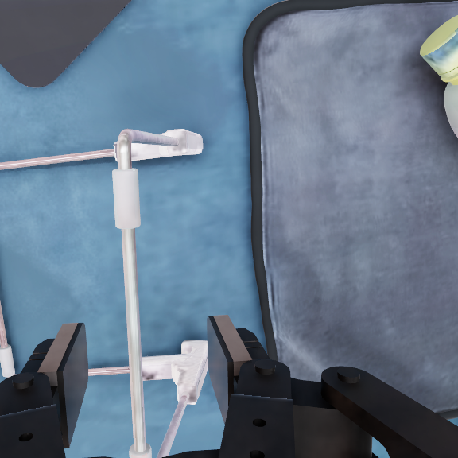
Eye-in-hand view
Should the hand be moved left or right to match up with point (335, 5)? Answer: Right
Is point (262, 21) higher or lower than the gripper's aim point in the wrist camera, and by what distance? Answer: Up: 5.7 in
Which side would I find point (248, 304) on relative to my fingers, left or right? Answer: Right
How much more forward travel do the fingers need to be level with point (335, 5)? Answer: 6.5 in
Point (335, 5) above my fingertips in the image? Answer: Yes
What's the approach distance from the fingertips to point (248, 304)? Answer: 6.7 in
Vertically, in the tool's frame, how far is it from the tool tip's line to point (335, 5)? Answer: Up: 6.2 in
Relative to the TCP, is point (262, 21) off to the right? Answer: Yes
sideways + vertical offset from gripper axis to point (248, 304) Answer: Right: 2.9 in; down: 1.7 in
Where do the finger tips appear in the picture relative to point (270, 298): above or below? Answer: Below
